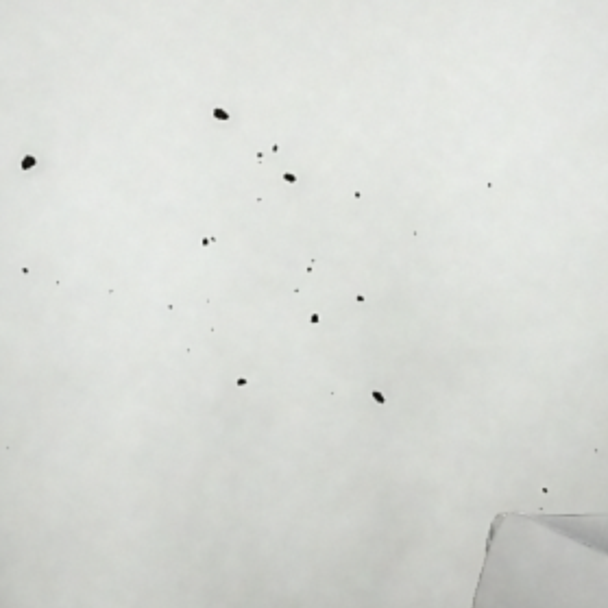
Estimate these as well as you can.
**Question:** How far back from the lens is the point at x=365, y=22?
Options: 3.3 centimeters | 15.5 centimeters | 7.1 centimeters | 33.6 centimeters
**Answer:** 33.6 centimeters

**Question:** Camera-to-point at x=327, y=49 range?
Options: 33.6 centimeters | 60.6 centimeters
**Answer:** 33.6 centimeters

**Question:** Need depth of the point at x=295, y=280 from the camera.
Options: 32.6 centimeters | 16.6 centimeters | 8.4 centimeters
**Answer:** 32.6 centimeters

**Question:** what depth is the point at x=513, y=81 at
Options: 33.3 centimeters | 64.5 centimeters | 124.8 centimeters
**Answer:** 33.3 centimeters

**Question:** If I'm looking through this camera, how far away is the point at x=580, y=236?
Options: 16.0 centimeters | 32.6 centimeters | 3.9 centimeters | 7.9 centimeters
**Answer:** 32.6 centimeters

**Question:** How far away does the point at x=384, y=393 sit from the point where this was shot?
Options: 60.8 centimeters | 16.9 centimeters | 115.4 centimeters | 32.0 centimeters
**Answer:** 32.0 centimeters

